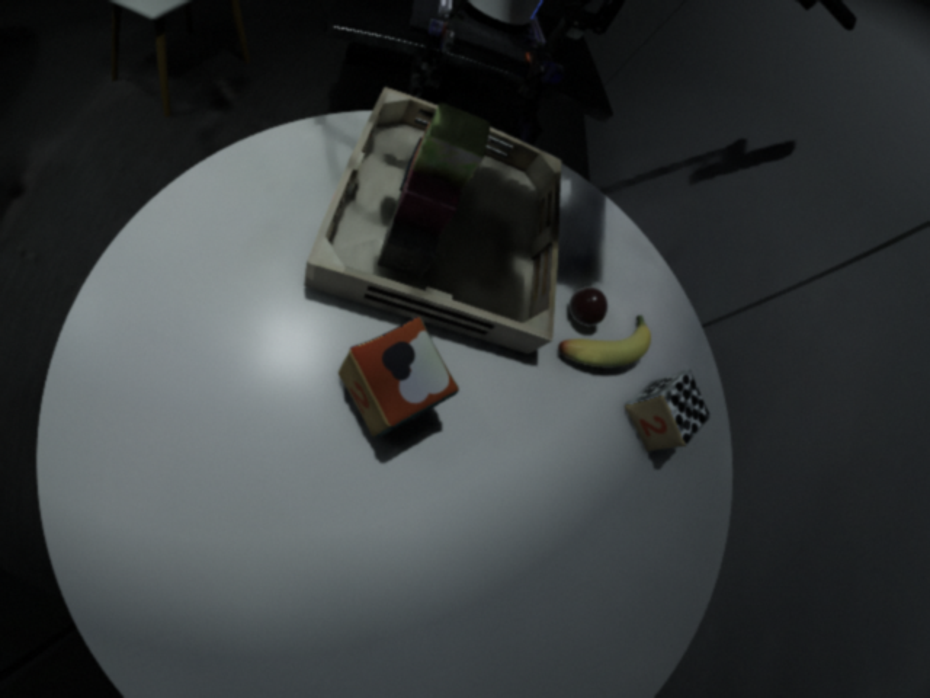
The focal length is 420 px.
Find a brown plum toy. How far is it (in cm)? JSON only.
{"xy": [586, 301], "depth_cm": 52.3}
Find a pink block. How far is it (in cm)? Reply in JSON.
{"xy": [420, 208], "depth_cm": 39.7}
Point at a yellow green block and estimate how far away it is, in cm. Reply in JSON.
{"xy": [454, 154], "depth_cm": 35.9}
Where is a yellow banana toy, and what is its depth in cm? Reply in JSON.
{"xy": [612, 352], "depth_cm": 52.0}
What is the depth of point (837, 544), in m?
0.528
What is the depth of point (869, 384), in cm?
55.7
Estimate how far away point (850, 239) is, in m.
0.635
